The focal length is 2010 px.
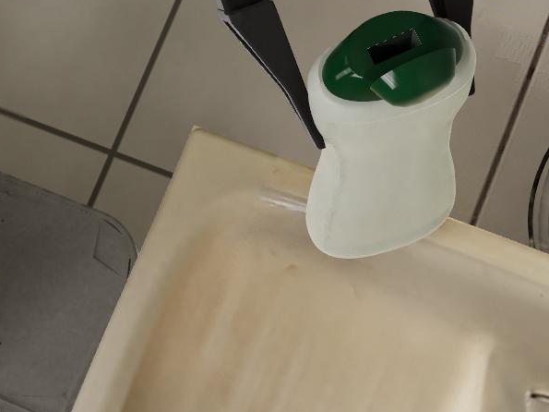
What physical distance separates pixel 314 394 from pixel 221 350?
6.0cm

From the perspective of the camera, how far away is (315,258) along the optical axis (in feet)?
3.832

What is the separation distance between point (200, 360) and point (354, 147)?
0.265 meters

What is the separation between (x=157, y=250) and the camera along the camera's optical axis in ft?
3.717

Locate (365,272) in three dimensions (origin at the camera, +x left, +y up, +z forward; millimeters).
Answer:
(-53, -39, 1172)

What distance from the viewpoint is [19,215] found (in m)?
1.806

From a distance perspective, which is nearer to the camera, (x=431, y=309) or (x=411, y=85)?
(x=411, y=85)

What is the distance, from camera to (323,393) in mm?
1160

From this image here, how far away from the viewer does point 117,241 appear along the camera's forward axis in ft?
5.897

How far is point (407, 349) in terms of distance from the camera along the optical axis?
1171 millimetres

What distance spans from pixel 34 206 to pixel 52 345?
0.420ft

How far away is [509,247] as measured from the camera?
1.126 meters

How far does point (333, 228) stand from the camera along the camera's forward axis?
3.440 ft

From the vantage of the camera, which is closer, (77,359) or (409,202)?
(409,202)

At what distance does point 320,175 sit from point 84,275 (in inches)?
31.94

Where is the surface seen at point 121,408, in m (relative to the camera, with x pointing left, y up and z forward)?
(0.086, -0.114, 1.128)

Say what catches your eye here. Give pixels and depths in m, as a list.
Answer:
- white bottle [389, 177]: 0.979 m

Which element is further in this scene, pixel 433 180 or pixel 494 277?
pixel 494 277
